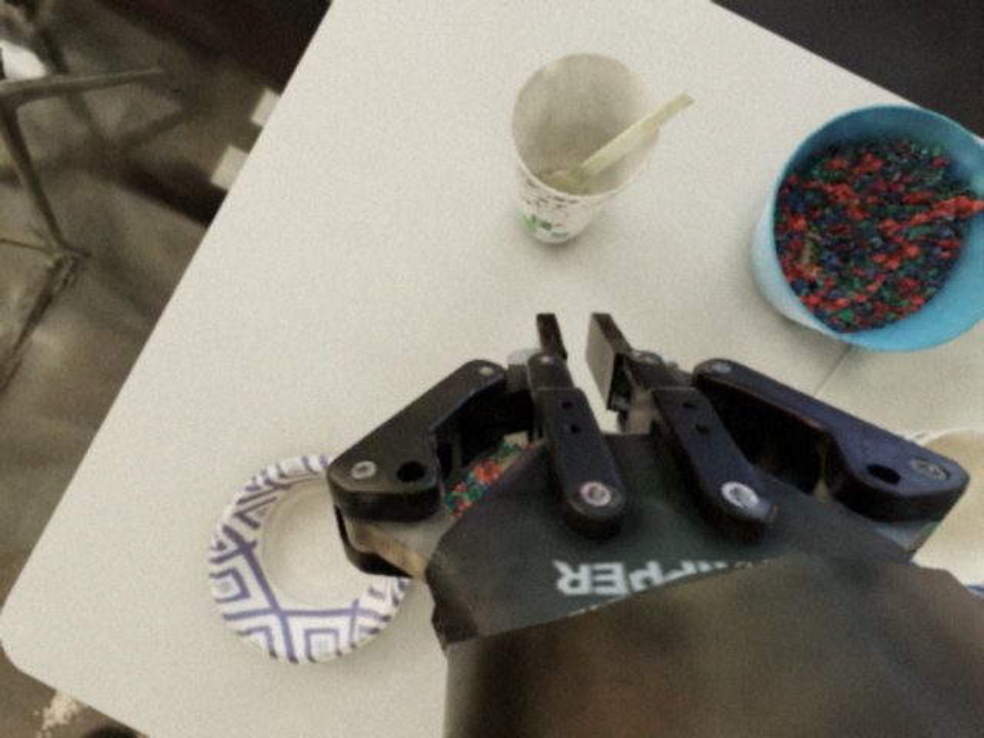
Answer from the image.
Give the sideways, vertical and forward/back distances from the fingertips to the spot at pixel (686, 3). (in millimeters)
Looks like 138 millimeters to the right, 169 millimeters up and 318 millimeters forward.
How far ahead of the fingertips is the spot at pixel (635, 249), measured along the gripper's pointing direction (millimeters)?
I'd say 204 millimeters.
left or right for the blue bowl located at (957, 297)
Right.
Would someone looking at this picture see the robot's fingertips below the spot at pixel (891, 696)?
No.
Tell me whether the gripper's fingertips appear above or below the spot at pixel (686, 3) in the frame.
In the frame, the gripper's fingertips are below the spot at pixel (686, 3).
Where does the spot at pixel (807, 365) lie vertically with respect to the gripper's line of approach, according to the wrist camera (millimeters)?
Target offset 99 millimeters down.
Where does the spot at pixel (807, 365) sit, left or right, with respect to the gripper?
It's right for the spot at pixel (807, 365).
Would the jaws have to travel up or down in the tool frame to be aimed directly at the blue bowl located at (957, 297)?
In the gripper's frame, the vertical direction toward the blue bowl located at (957, 297) is down.
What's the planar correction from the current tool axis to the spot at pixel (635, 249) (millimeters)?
In the gripper frame, pointing the fingers straight at the spot at pixel (635, 249) calls for a shift of 91 millimeters to the right and 15 millimeters down.
